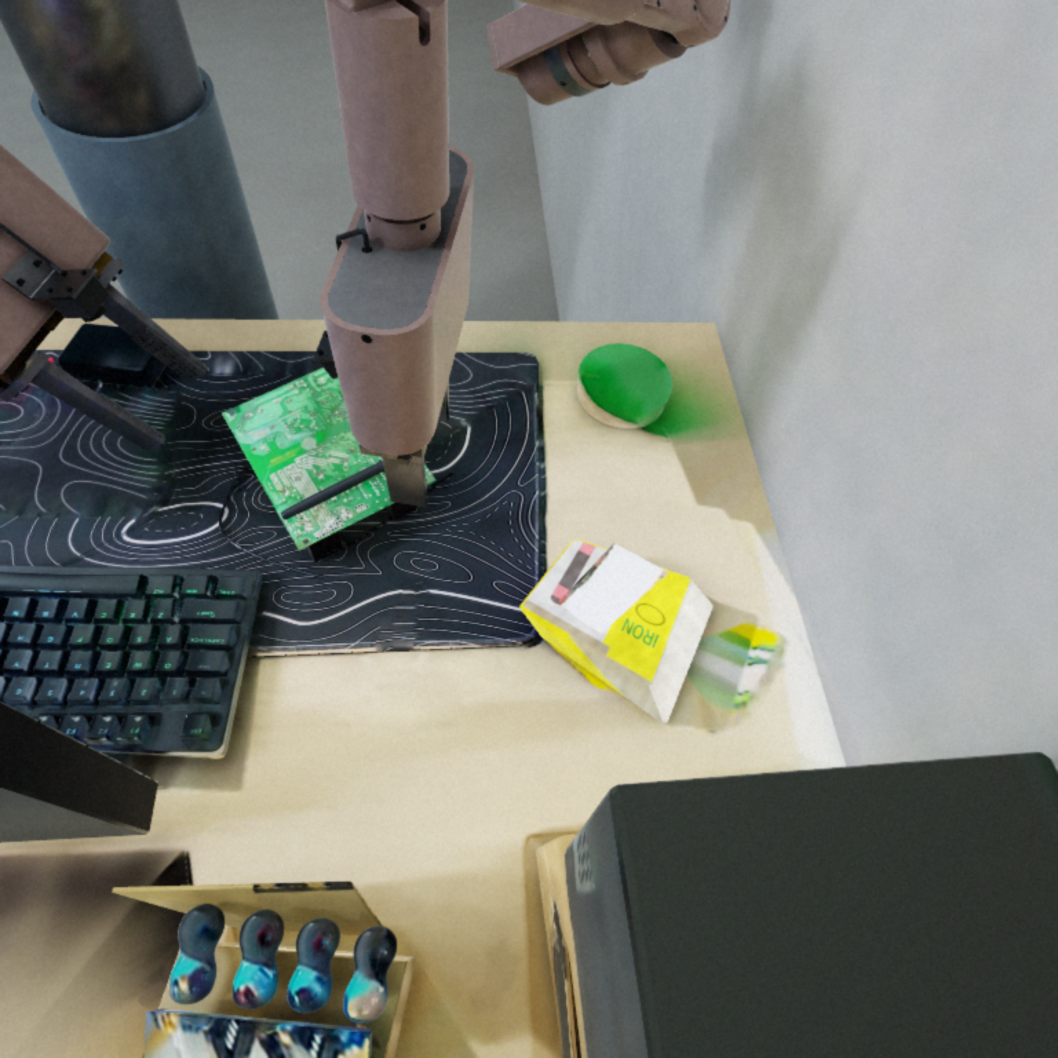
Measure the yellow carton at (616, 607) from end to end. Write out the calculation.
Real size ≈ 12.5 cm
Edge pixels: (553, 563), (691, 661)
Size in pixels = sqrt((691 - 553)^2 + (661 - 563)^2) = 169 px
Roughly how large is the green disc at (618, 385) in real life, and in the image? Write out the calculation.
Real size ≈ 8.6 cm
Edge pixels: (577, 379), (670, 393)
Size in pixels = sqrt((670 - 577)^2 + (393 - 379)^2) = 94 px
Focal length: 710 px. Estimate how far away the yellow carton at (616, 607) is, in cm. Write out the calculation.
Distance = focal length * real size / size in pixels = 710 * 12.5 / 169 = 52.5 cm
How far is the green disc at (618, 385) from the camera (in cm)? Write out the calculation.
Distance = focal length * real size / size in pixels = 710 * 8.6 / 94 = 65.0 cm
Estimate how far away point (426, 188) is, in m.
0.322
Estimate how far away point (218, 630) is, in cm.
48.6
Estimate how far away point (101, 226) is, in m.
0.791
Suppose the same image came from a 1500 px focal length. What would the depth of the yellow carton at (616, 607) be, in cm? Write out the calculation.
Distance = focal length * real size / size in pixels = 1500 * 12.5 / 169 = 110.9 cm
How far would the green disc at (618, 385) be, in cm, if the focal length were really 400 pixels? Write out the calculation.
Distance = focal length * real size / size in pixels = 400 * 8.6 / 94 = 36.6 cm
